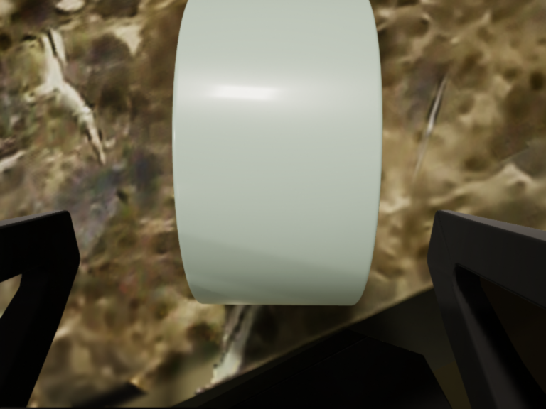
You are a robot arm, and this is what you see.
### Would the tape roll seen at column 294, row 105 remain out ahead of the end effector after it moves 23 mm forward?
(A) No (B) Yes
A

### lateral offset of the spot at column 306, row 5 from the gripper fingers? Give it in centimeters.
right: 1.3 cm

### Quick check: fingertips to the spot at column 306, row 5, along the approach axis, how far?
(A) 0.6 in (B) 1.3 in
B

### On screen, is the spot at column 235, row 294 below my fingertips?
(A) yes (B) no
A

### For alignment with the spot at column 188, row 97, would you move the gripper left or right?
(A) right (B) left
B

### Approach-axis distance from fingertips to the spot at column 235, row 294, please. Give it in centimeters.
0.9 cm

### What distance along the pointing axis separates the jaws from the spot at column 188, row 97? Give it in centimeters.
1.1 cm

